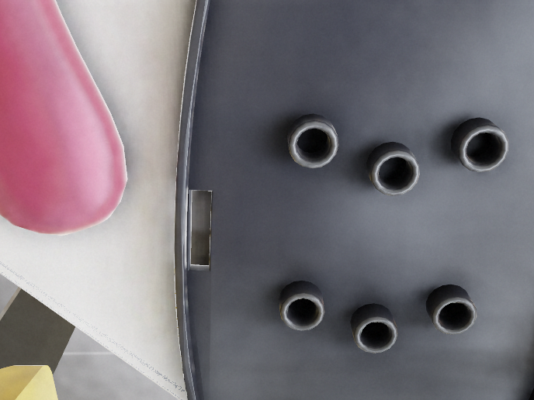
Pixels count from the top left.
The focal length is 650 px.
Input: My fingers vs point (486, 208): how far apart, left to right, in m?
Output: right by 0.020 meters
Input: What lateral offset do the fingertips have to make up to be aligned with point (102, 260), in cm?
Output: left by 3.4 centimeters
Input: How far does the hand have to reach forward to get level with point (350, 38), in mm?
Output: approx. 13 millimeters
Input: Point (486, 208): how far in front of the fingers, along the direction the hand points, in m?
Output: approx. 0.009 meters
